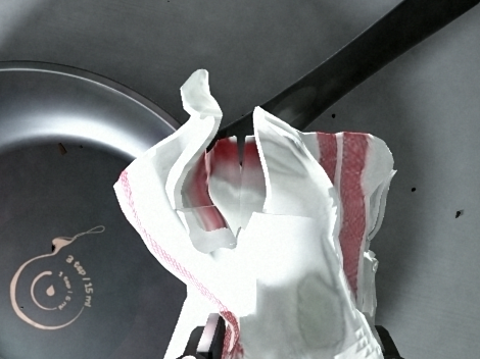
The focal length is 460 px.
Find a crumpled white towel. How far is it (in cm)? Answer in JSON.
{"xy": [268, 251], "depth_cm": 15.2}
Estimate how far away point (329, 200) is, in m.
0.155
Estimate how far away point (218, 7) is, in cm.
35.2
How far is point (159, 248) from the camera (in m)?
0.193
